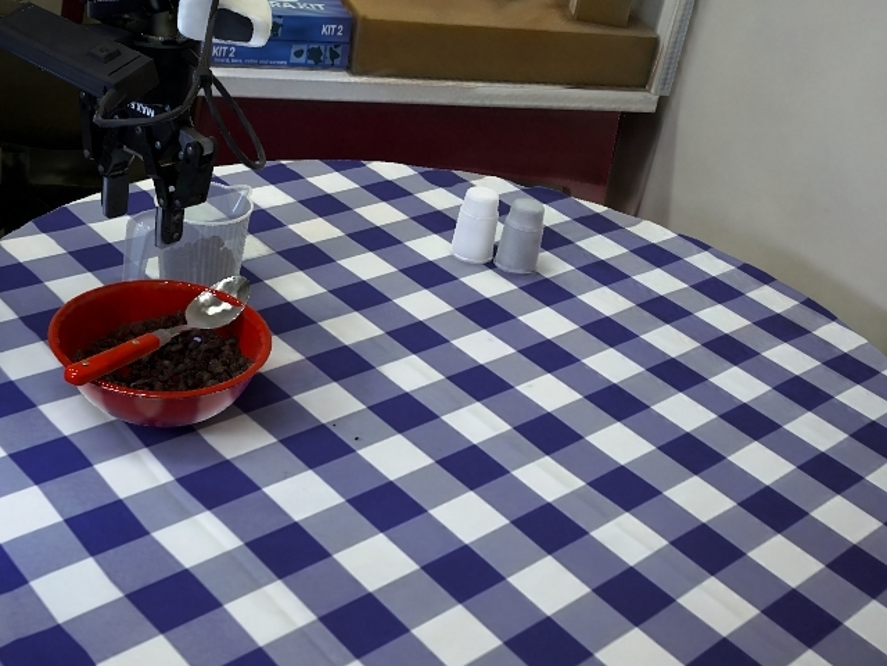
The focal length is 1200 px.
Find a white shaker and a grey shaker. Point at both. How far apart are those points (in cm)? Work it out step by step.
White shaker: at (477, 235), depth ≈ 119.1 cm
Grey shaker: at (524, 214), depth ≈ 117.2 cm
Difference in the image plane ≈ 4.9 cm
Depth difference = 119.1 − 117.2 = 1.9 cm
Total distance = √(difference in the image plane² + depth difference²) = √(4.9² + 1.9²) = 5.3 cm
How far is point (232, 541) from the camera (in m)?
0.803
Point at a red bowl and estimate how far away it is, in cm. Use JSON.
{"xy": [183, 411], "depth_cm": 86.0}
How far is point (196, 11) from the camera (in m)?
0.868
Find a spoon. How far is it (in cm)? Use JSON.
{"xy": [207, 317], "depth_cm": 94.9}
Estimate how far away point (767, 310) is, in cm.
122.6
